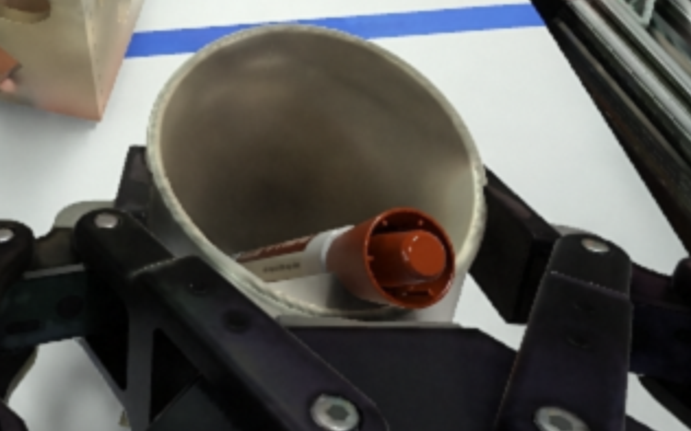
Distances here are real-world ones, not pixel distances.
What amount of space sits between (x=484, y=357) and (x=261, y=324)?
34 mm

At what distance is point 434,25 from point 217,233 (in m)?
0.31

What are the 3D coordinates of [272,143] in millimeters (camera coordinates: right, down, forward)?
(-24, -23, 200)

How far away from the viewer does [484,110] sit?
453 mm

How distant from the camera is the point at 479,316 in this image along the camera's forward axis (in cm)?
38.4

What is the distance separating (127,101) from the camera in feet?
1.28

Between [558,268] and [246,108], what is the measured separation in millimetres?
95

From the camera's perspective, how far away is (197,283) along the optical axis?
0.306ft

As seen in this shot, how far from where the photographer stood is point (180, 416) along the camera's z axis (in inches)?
3.18

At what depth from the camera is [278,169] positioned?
210mm

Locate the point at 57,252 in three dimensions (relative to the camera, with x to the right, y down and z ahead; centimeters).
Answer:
(-5.2, 0.7, 10.9)

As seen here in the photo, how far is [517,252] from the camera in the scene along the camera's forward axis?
0.477ft

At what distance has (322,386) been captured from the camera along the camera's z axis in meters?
0.08

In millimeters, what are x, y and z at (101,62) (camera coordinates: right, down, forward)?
(-144, -91, 346)

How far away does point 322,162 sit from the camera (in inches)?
8.04
